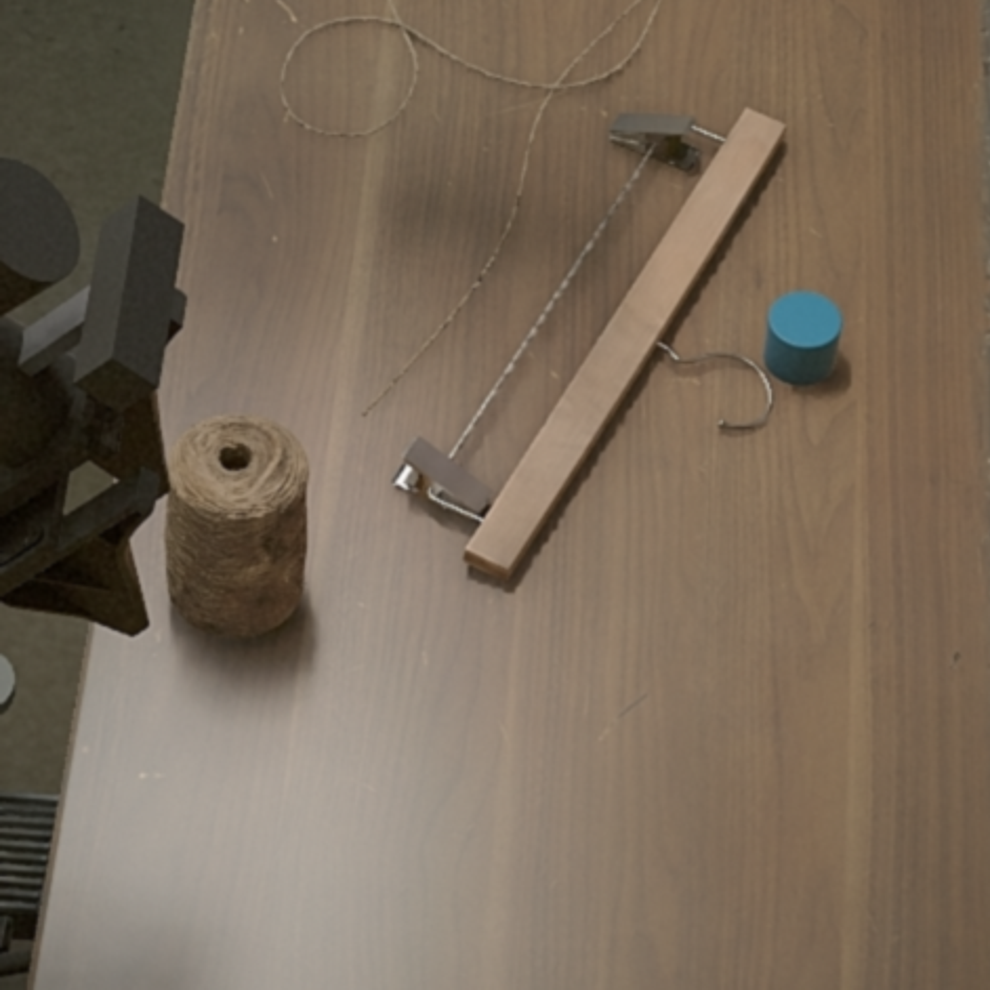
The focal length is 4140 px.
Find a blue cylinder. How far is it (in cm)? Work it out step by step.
Location: (791, 349)
Edge pixels: (794, 384), (810, 292)
Apparent size = √((810 − 794)² + (384 − 292)²) = 93 px
Physical size ≈ 5.0 cm
Distance = focal length × physical size / apparent size = 4140 × 5.0 / 93 = 222.6 cm
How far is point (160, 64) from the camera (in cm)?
353.9
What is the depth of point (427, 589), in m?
2.137
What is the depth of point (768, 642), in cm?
213.3
